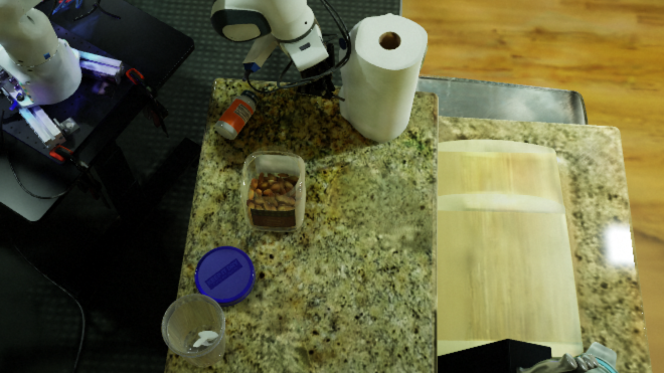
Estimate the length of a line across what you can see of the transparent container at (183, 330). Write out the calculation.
Real size ≈ 10.5 cm
Edges: (161, 330), (225, 330)
Size in the image = 225 − 161 = 64 px
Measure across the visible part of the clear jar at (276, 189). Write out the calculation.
Real size ≈ 12.2 cm
Edges: (240, 189), (305, 189)
Size in the image = 305 − 240 = 65 px
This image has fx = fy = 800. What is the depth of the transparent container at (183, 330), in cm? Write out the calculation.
Depth = focal length × real size / size in the image = 800 × 10.5 / 64 = 131.2 cm
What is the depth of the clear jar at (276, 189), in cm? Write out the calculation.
Depth = focal length × real size / size in the image = 800 × 12.2 / 65 = 150.2 cm
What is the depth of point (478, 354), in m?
1.485
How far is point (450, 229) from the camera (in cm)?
174.1
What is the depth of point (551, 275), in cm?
170.7
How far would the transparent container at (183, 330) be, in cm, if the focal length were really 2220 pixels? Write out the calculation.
Depth = focal length × real size / size in the image = 2220 × 10.5 / 64 = 364.2 cm
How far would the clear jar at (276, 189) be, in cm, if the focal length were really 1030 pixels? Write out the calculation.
Depth = focal length × real size / size in the image = 1030 × 12.2 / 65 = 193.3 cm
